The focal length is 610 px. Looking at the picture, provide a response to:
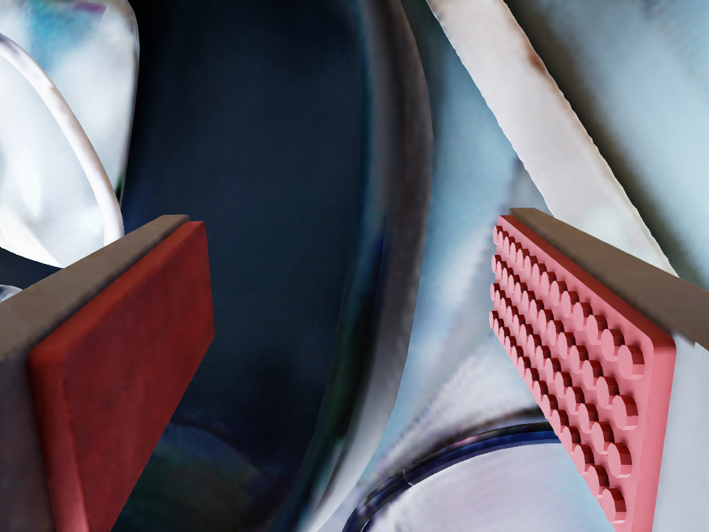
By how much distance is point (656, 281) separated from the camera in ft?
0.213

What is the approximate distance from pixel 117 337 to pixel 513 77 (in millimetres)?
109

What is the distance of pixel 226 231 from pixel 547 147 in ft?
0.267

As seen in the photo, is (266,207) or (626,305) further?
(266,207)

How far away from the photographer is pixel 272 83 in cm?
15.1

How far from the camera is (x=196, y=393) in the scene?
0.170m

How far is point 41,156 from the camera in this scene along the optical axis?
0.151 m

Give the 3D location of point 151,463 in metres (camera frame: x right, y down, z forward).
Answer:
(-0.061, 0.059, 0.184)

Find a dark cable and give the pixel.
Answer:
(516, 435)

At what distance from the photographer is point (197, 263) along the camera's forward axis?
9.9 centimetres

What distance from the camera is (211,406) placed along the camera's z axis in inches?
6.63

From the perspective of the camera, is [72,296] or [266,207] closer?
[72,296]

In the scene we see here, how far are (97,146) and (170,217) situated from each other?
0.061 metres

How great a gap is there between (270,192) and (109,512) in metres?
0.101

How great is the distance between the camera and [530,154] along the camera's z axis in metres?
0.137

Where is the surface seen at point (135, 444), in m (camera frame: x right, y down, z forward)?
(-0.025, 0.020, 0.069)

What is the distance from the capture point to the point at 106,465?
0.061 m

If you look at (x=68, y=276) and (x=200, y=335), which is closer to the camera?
(x=68, y=276)
